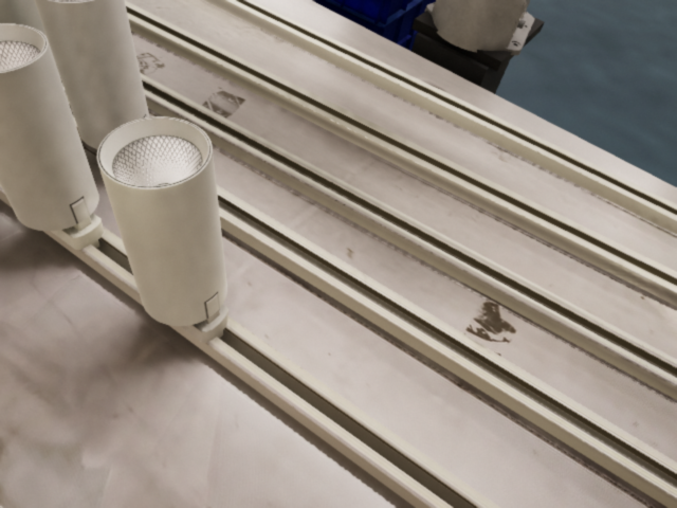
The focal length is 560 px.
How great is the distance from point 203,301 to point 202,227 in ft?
0.280

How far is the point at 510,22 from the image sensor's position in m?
0.910

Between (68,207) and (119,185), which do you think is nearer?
(119,185)

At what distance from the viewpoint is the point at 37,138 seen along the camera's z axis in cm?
44.8

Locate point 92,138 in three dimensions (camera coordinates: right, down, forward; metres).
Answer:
(-0.260, -0.122, 0.588)

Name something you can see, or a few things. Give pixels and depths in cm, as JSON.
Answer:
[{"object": "white light fixture", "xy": [165, 246], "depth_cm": 39.9}]

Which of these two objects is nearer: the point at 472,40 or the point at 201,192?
the point at 201,192

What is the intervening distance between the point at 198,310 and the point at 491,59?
0.697 meters

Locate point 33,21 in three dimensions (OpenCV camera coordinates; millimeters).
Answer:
(-327, -249, 597)

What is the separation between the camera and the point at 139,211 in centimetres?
37.2

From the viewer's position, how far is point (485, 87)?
3.259 ft

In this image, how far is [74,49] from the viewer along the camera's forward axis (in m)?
0.508

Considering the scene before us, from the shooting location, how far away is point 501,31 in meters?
0.918

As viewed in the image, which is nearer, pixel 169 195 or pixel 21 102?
pixel 169 195

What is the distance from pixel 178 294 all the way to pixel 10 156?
17.8 cm

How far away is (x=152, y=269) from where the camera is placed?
420 millimetres

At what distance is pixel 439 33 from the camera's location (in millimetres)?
950

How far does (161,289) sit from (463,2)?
2.364 feet
